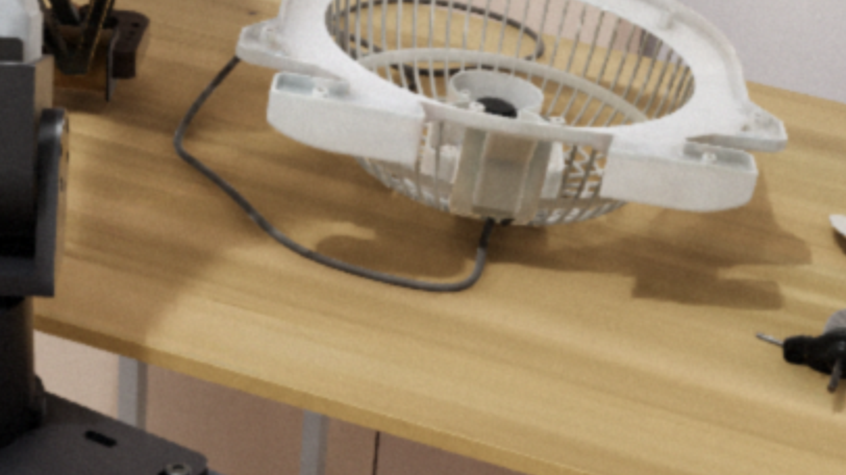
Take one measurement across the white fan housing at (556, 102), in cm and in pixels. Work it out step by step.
True size ≈ 26.4 cm
Opposite edges: (281, 2), (758, 175)
Apparent size = √((758 - 281)² + (175 - 2)²) = 507 px
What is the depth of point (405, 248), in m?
0.896
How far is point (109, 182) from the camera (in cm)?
92.1
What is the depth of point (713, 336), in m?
0.854
